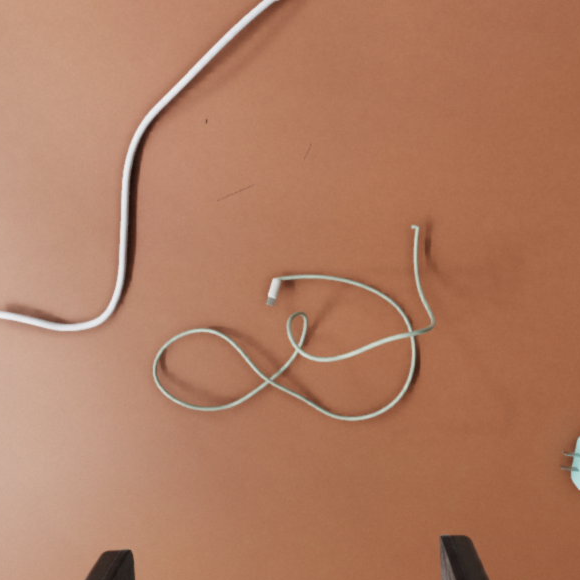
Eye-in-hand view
Checking the spot at column 270, row 292 against the white charger cable at pixel column 411, row 334, the one nearer my gripper is the white charger cable at pixel column 411, row 334.
To reach the spot at column 340, row 279, the hand has to go right.
To be level with the spot at column 340, row 279, the gripper must still advance 44.5 centimetres.
